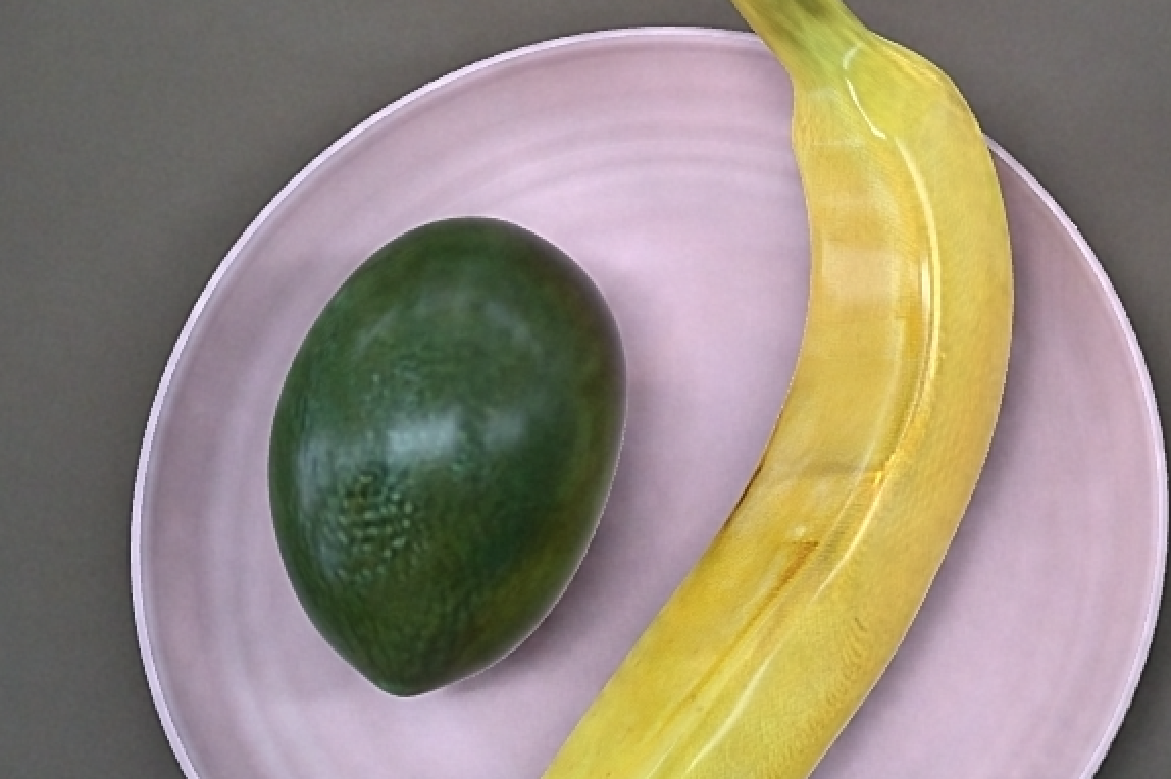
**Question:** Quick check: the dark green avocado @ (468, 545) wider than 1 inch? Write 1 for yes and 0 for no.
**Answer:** 1

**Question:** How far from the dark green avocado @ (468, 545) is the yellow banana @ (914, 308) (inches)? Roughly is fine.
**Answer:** 4 inches

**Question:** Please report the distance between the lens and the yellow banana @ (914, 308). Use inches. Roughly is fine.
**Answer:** 15 inches

